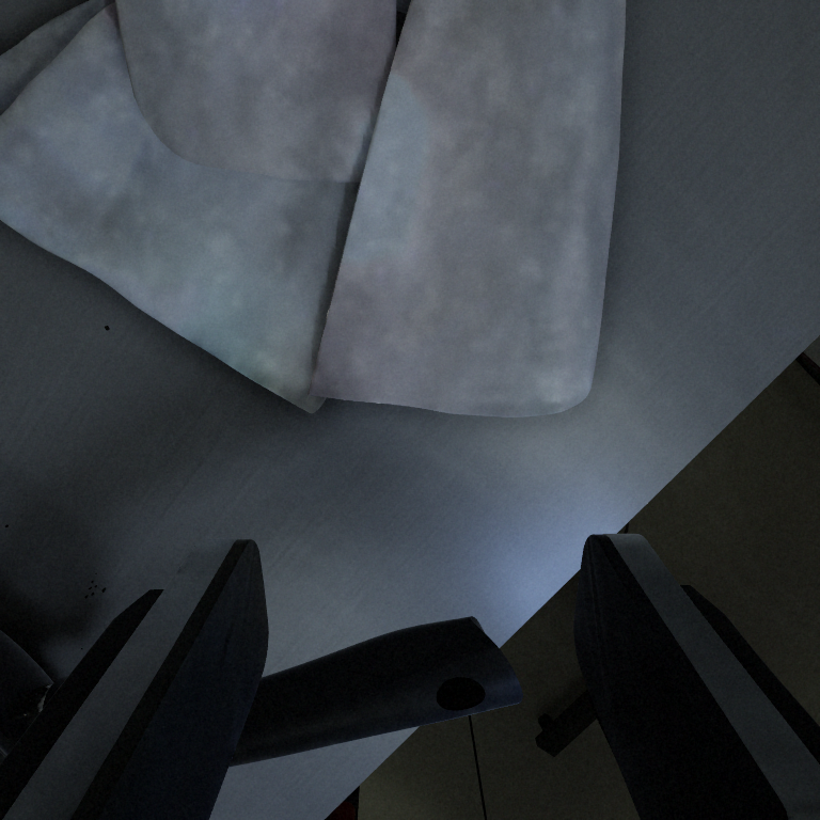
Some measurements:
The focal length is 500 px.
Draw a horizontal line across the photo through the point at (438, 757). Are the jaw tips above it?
yes

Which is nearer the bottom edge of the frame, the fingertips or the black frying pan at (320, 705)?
the black frying pan at (320, 705)

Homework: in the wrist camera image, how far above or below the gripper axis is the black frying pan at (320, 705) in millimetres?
81 down

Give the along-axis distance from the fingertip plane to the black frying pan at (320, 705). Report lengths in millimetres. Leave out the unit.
47

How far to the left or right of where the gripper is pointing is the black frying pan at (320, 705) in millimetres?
28 left

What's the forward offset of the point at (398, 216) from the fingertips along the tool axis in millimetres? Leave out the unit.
111

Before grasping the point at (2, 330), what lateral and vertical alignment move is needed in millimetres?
162 left, 13 up

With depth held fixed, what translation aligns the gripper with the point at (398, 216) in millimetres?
5 left, 54 up

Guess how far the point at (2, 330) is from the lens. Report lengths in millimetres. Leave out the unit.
194

